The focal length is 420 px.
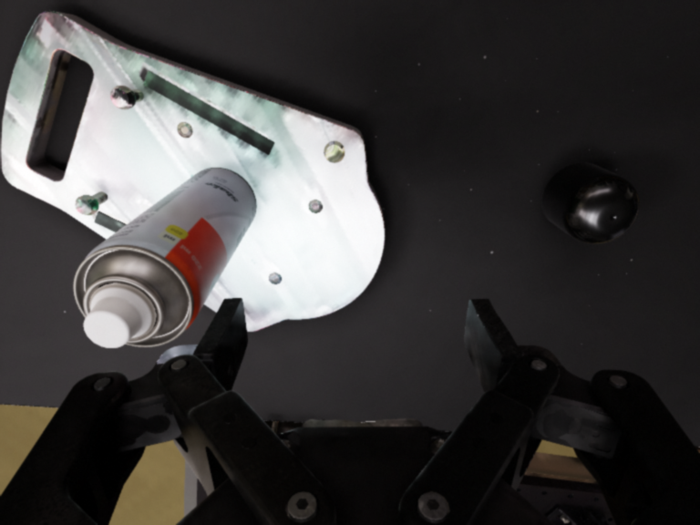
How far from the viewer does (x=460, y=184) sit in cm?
32.7

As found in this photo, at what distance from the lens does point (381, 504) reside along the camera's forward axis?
0.08 m

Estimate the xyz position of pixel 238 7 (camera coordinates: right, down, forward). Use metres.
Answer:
(-0.073, -0.167, 0.275)

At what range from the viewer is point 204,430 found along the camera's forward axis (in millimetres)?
92

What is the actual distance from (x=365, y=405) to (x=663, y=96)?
1.178 feet

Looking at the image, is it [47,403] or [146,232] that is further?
[47,403]

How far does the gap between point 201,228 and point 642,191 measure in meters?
0.33

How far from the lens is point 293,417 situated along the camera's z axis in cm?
43.0

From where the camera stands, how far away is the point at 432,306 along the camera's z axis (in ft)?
1.23

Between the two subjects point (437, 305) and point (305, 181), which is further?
point (437, 305)

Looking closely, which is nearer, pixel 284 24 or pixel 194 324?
pixel 284 24

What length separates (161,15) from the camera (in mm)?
276

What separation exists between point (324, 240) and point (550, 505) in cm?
40.0

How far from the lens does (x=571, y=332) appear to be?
0.39 metres

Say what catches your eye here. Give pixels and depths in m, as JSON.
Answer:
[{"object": "black cap", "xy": [595, 197], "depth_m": 0.283}, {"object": "mounting plate", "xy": [293, 148], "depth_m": 0.293}]

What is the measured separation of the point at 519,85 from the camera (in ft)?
0.97

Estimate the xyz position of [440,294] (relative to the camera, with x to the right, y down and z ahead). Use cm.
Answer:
(8.0, 2.9, 36.9)

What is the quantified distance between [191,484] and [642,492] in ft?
1.58
